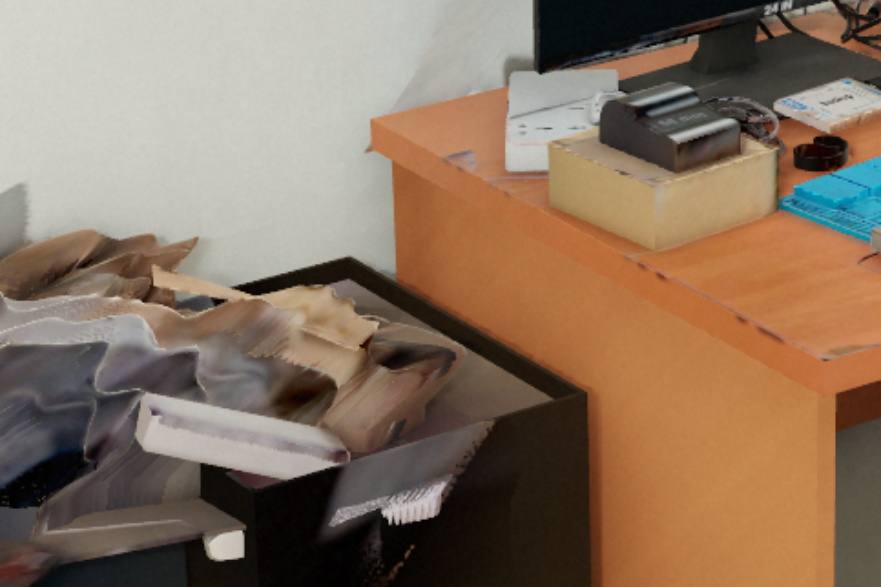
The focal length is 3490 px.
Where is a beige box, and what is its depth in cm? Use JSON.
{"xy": [653, 210], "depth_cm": 283.9}
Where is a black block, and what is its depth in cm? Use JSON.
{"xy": [655, 126], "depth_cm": 286.7}
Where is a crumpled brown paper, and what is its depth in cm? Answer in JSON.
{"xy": [362, 349], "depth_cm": 283.6}
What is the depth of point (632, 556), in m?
2.978
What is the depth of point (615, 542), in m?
2.994
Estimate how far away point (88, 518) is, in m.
2.740
